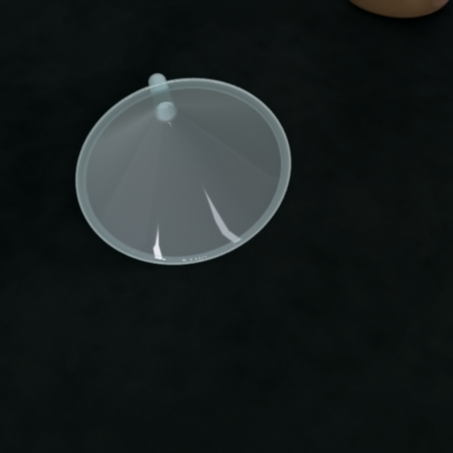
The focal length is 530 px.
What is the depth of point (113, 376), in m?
0.222
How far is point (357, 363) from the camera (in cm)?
22.5
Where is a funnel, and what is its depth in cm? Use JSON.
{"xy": [202, 138], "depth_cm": 26.4}
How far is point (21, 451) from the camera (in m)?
0.207
